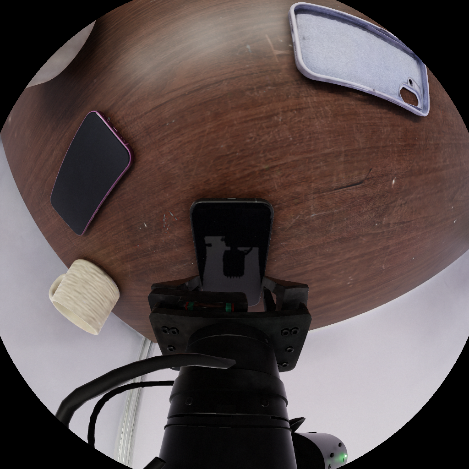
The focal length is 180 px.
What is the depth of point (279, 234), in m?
0.169
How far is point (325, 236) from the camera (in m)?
0.168
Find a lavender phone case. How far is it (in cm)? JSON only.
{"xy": [332, 66], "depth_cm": 7.4}
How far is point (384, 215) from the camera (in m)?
0.149
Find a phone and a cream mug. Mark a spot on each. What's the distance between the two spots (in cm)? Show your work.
Phone: at (226, 236), depth ≈ 15.6 cm
Cream mug: at (87, 305), depth ≈ 16.6 cm
Gap across the image ≈ 21.4 cm
Depth gap = 16.6 − 15.6 = 1.0 cm
Total distance = √(gap across the image² + depth gap²) = √(21.4² + 1.0²) = 21.4 cm
